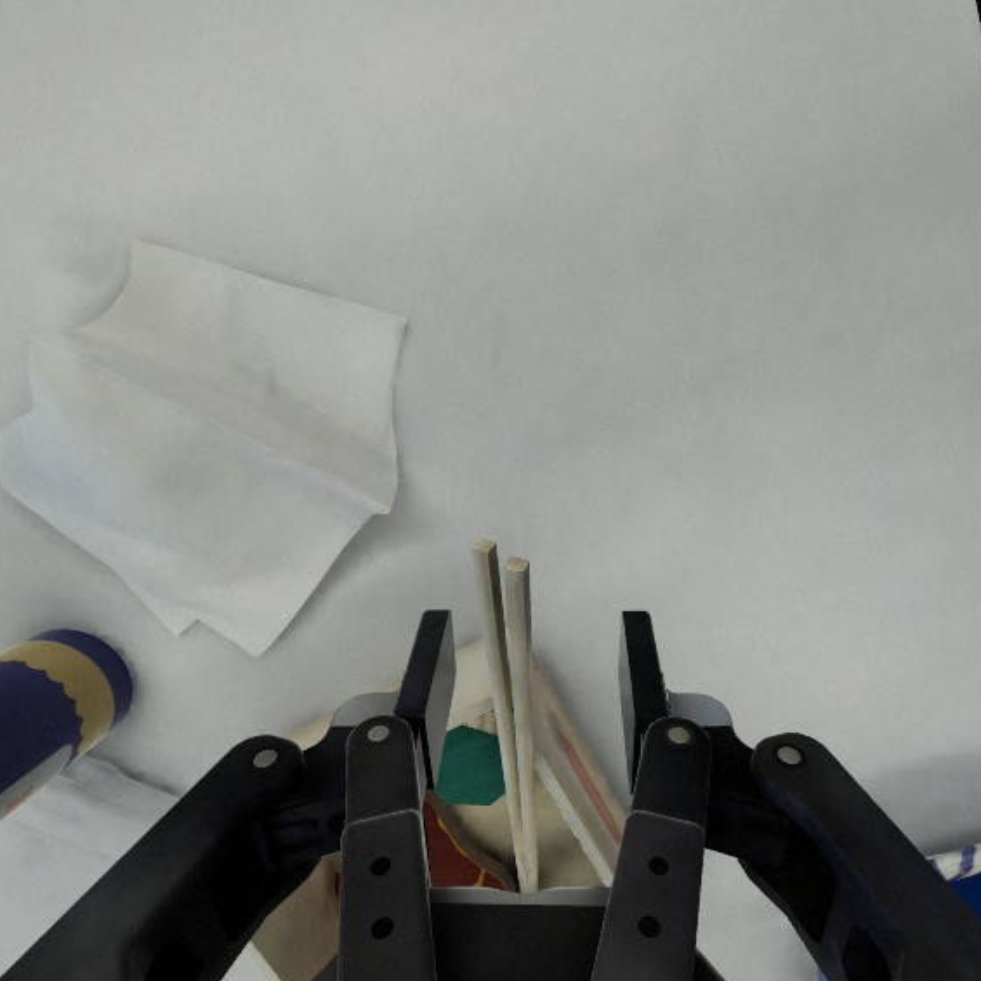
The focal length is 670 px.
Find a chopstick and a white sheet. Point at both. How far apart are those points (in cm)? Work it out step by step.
Chopstick: at (499, 672), depth ≈ 19.3 cm
White sheet: at (136, 452), depth ≈ 20.6 cm
Gap in the image plane ≈ 13.1 cm
Depth gap = 20.6 − 19.3 = 1.3 cm
Total distance = √(gap in the image plane² + depth gap²) = √(13.1² + 1.3²) = 13.2 cm
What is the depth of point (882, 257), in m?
0.25
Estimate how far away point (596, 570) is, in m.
0.27
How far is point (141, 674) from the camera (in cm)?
28.4
